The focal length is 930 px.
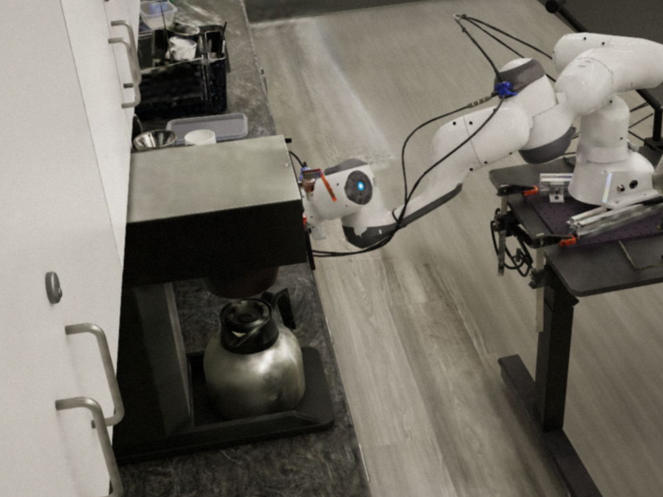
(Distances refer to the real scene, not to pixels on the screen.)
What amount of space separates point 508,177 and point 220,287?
1273 mm

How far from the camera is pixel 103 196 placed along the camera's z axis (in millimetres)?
1076

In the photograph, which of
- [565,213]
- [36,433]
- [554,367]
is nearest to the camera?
[36,433]

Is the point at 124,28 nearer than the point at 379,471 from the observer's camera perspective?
Yes

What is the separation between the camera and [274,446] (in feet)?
4.997

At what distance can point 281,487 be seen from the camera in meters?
1.445

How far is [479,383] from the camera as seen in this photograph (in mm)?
2938

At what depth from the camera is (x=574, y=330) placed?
123.21 inches

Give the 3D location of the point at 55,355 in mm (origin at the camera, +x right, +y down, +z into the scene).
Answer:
(-206, 80, 695)

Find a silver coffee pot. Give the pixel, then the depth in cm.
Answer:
(232, 364), 150.7 cm

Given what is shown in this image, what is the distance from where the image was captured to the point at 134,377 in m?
1.422

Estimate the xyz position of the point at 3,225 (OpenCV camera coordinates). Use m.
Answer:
(-0.210, -0.014, 0.597)

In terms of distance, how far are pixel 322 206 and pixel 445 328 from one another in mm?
1478

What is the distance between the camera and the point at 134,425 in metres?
1.470

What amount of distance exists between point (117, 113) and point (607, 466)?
72.43 inches

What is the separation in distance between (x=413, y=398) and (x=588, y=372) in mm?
562

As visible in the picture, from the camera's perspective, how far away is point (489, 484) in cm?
257.8
